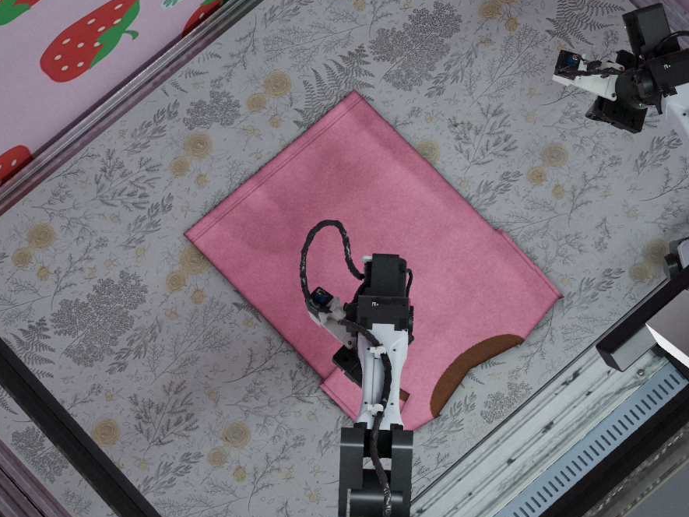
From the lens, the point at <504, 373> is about 15 feet away.
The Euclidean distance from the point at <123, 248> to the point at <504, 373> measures 2 feet.
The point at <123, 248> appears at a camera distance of 15 feet.
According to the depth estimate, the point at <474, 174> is 15 feet from the camera.
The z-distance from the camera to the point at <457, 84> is 15 feet.
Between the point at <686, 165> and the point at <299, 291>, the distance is 2 feet.
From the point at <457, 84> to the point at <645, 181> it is 1 foot.
